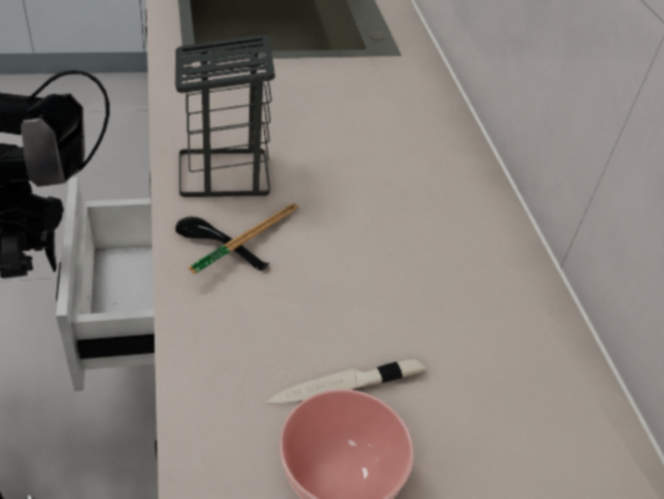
measured depth of the dark grey dish rack at (242, 79) - 102.5 cm
measured depth of the black spoon at (202, 227) - 108.0 cm
measured depth of the pink bowl at (328, 455) - 85.3 cm
measured depth of the white knife at (339, 378) - 93.4 cm
